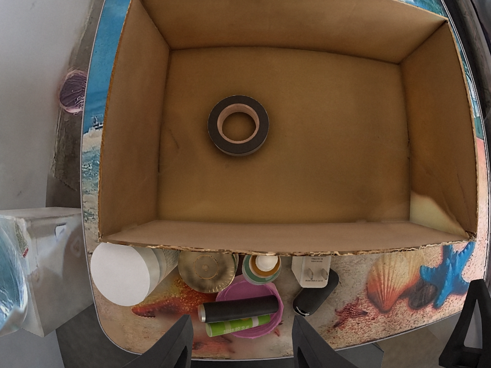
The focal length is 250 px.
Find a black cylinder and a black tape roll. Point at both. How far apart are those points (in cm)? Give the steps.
Black cylinder: at (254, 307), depth: about 22.3 cm
Black tape roll: at (227, 148), depth: about 23.5 cm
Offset across the image: about 15.4 cm
Depth offset = 23.5 - 22.3 = 1.2 cm
Total distance = sqrt(offset across the image^2 + depth offset^2) = sqrt(15.4^2 + 1.2^2) = 15.4 cm
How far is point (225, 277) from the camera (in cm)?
21.3
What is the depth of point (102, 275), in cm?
15.5
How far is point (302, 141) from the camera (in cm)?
25.3
